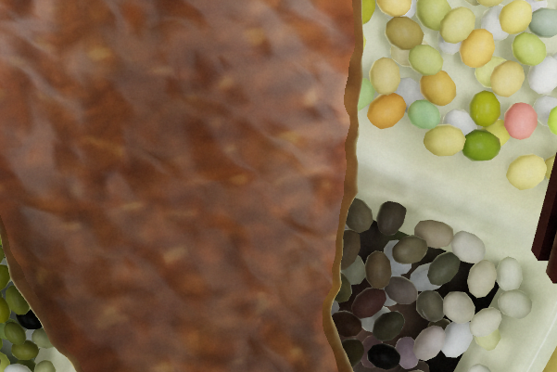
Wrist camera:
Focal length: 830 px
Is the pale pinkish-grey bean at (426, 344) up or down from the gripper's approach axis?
Shift down.
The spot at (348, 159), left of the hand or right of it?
right
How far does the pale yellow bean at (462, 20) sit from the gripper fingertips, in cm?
Around 9cm to the pale yellow bean at (462, 20).
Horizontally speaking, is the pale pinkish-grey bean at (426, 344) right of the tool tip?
Yes
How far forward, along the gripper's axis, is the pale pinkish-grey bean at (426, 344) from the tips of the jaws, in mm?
It's 49mm.
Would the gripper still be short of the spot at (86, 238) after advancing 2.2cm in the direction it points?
Yes
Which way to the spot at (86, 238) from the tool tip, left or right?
Left, I think.
